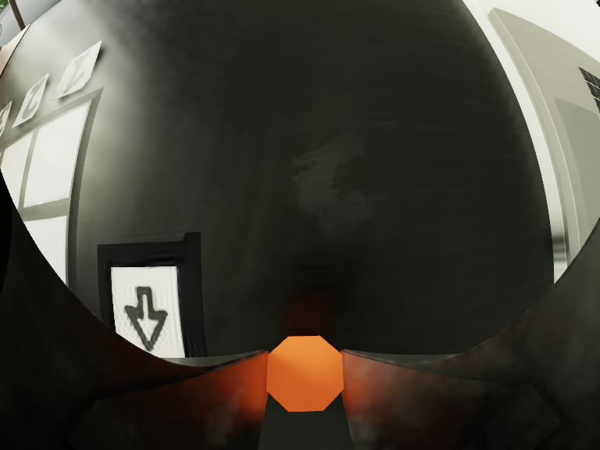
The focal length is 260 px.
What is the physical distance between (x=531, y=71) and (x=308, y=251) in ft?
0.73

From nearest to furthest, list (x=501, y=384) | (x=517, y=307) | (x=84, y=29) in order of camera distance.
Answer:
(x=501, y=384)
(x=517, y=307)
(x=84, y=29)

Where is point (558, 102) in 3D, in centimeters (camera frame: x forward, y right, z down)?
(11.6, 20.5, -9.7)

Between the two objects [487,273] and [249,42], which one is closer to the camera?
[487,273]

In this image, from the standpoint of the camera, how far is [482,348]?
0.068 feet

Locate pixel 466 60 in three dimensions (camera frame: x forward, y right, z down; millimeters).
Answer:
(149, 133, -131)

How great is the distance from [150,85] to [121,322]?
0.17 metres

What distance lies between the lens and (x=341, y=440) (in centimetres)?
11.9

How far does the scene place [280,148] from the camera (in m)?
0.14

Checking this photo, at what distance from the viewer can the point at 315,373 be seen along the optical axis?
8.4 centimetres

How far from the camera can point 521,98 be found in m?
0.14

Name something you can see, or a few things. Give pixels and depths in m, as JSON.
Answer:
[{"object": "orange block", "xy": [299, 374], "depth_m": 0.084}, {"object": "label", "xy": [83, 70], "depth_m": 0.164}]

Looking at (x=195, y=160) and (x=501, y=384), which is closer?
(x=501, y=384)

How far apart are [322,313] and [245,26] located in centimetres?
20.9

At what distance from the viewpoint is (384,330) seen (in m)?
0.13

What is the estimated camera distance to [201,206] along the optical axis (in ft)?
0.46

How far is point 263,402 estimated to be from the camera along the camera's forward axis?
0.07 metres

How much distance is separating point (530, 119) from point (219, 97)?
0.23m
